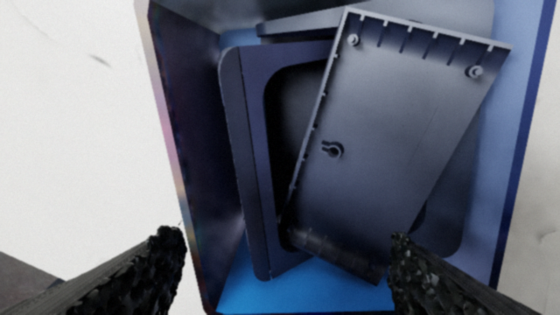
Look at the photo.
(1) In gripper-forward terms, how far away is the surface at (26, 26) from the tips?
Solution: 0.137 m
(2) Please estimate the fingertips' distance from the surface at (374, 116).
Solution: 0.082 m
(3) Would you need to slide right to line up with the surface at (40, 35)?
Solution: nope
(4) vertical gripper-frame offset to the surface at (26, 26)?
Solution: up 0.071 m
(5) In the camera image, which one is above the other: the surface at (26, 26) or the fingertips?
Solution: the surface at (26, 26)
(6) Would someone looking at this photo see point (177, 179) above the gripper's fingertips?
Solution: yep
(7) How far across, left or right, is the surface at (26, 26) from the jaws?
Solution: left 0.190 m
